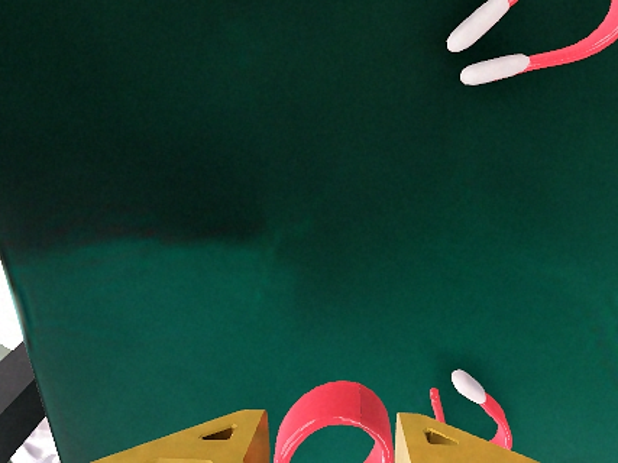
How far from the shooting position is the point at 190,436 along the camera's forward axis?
0.247 ft

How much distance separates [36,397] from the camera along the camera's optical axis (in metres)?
0.386

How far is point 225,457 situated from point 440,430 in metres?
0.036

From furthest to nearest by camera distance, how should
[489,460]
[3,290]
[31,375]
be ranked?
[3,290] > [31,375] > [489,460]

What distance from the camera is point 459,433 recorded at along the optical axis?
7.5 centimetres

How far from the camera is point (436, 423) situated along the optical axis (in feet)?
0.261

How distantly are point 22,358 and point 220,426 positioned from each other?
407 millimetres

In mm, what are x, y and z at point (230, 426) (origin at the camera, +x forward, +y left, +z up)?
(79, 13, -34)

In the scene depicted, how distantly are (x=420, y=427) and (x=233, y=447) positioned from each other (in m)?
0.032

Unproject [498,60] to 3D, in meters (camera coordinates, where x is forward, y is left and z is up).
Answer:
(0.102, -0.043, 0.039)

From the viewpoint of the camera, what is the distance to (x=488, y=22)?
0.321ft

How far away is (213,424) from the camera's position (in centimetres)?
8.0

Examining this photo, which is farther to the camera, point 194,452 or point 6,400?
point 6,400

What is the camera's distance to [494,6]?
97 millimetres

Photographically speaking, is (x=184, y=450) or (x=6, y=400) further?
(x=6, y=400)

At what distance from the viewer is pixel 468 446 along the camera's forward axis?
0.232 feet
